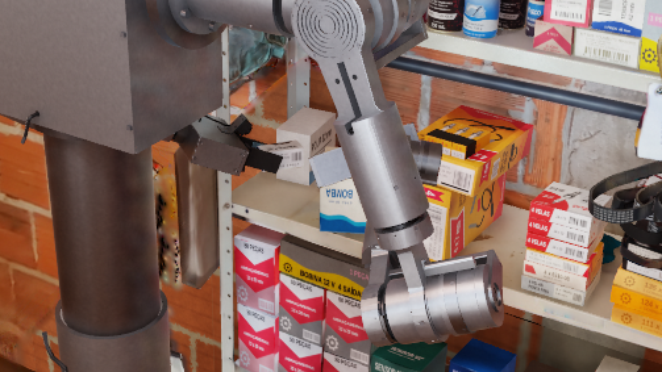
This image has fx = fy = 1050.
How far does the small box near (290, 147) lie from the point of view of this shot (m)?
Answer:
About 1.69 metres
How far does the point at (95, 293) lie from the point of view of this shot (m)?
Answer:
About 1.39 metres
How far does the red carton near (575, 1) lie from the point of view of this shot (m)?
Answer:
About 1.45 metres
How far does the point at (116, 21) lie from the point of view of this shot (m)?
Answer:
About 1.14 metres
How far does the point at (275, 151) lie from the point of view of this shot (m)?
Answer:
About 1.68 metres
How far does the point at (566, 243) lie from the point of view of this shot (m)?
Answer:
About 1.60 metres
If I drew a straight line from the red carton near (575, 1) to the small box near (290, 147), how long would it be (m)?
Answer:
About 0.51 metres
